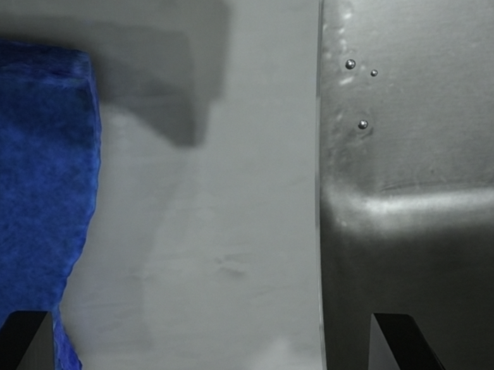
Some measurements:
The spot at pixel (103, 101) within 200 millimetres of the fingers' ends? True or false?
true
